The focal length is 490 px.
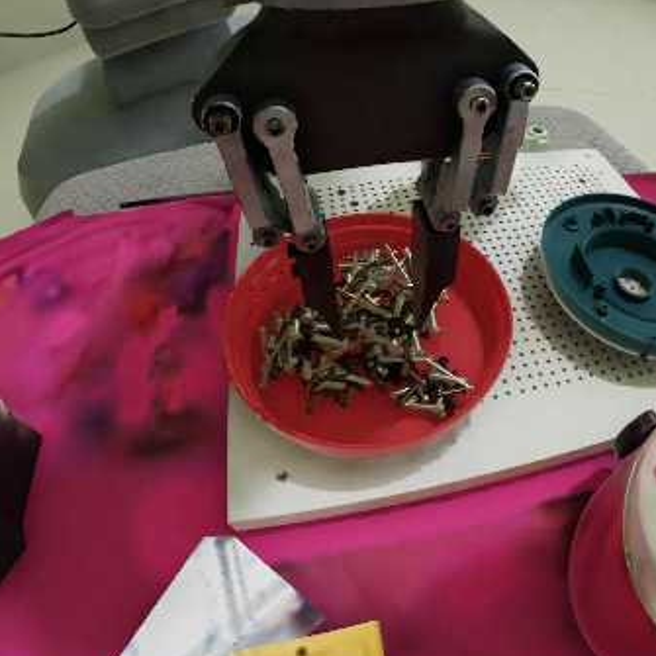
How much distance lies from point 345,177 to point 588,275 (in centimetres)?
18.1

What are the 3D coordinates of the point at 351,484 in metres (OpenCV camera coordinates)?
(0.009, 0.064, 0.194)

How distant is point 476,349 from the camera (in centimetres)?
22.5

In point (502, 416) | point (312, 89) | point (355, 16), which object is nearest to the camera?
point (355, 16)

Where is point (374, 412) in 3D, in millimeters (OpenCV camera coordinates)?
(20, 37, 211)

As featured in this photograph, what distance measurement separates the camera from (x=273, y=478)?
19.9 centimetres

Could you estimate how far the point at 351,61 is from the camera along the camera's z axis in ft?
0.351

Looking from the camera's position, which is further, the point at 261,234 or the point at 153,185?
the point at 153,185

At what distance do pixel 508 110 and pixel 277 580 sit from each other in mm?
169

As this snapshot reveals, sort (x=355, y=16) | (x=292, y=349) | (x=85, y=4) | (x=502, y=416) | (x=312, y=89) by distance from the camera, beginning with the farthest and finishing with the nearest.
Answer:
(x=85, y=4) > (x=292, y=349) > (x=502, y=416) > (x=312, y=89) > (x=355, y=16)

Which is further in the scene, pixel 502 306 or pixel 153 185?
pixel 153 185

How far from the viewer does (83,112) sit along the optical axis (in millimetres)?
641

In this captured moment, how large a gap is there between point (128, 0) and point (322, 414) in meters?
0.479

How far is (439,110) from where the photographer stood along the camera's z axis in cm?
11.9

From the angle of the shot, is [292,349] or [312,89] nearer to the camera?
[312,89]

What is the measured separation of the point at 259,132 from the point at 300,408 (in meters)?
0.134

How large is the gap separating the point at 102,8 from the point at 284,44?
465 mm

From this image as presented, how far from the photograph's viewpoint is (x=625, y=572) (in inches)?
4.63

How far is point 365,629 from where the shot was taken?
0.148 metres

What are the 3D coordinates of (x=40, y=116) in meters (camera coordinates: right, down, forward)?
(-0.507, -0.364, 0.696)

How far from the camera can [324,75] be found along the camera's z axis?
4.30 inches

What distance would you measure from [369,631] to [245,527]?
0.237ft

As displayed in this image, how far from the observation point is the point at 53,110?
27.06 inches
